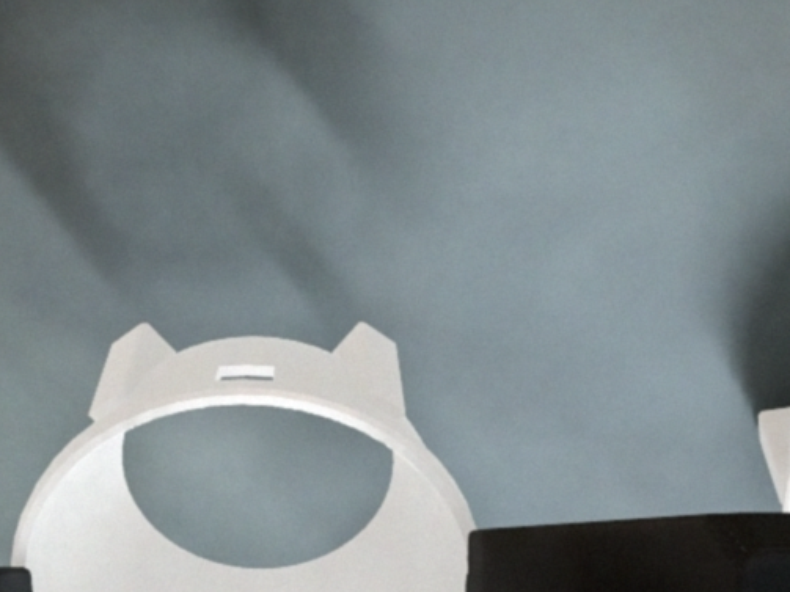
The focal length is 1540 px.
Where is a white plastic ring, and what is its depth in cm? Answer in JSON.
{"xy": [380, 577], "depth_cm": 14.1}
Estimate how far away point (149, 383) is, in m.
0.126
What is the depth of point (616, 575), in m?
0.070
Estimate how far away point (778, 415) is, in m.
0.169
